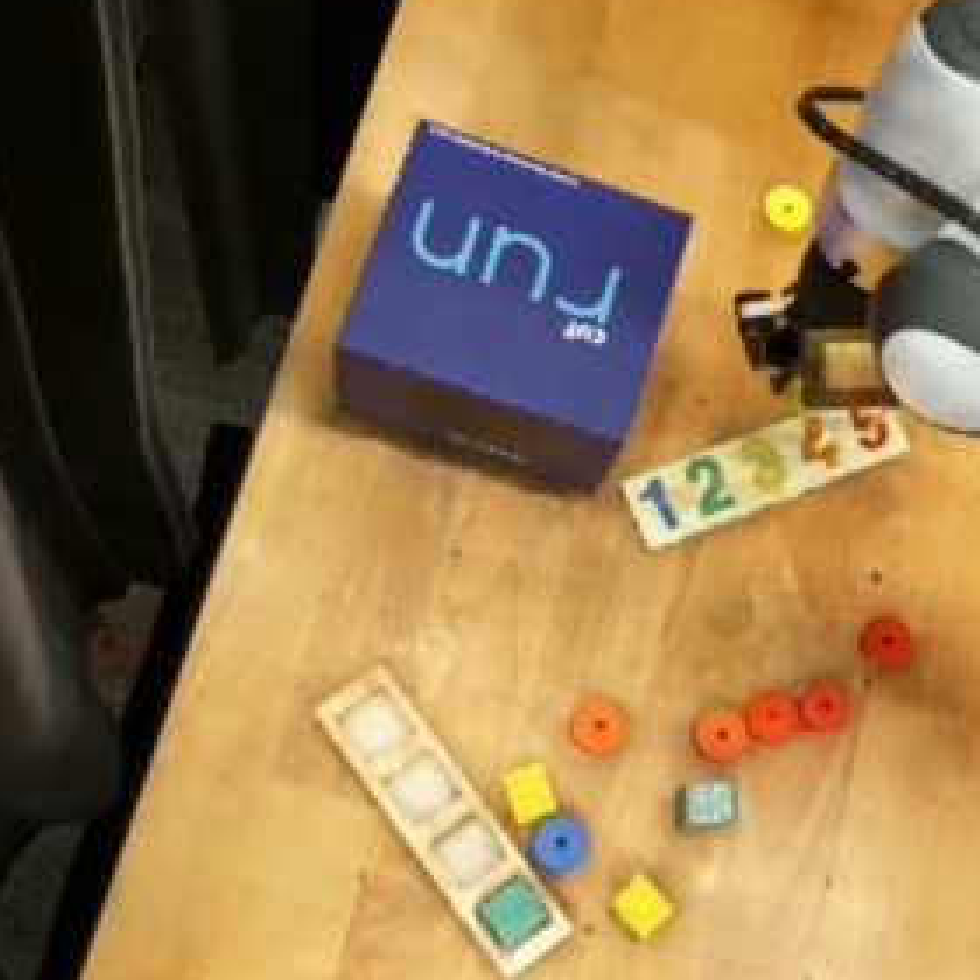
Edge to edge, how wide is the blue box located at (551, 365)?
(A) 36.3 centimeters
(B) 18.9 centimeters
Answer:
B
